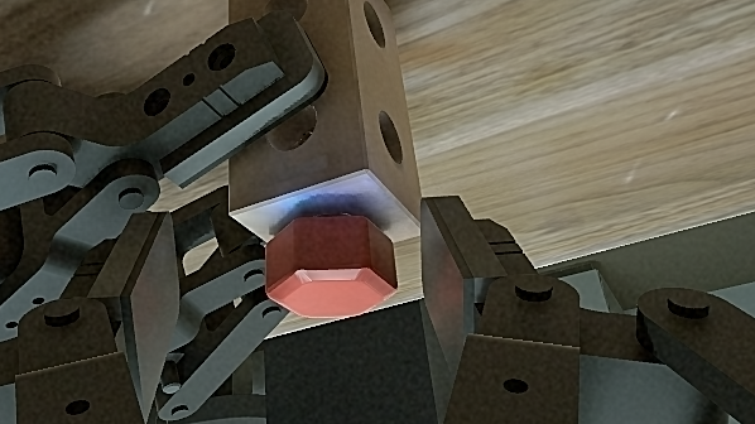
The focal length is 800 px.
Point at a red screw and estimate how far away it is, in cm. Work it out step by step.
Position in the image: (350, 276)
Endpoints: (265, 265), (395, 265)
Apparent size = 395 − 265 = 130 px
True size ≈ 2.5 cm
Distance = focal length × true size / apparent size = 800 × 2.5 / 130 = 15.4 cm
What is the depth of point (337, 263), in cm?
14.4
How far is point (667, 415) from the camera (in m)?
0.101
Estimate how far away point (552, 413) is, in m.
0.076
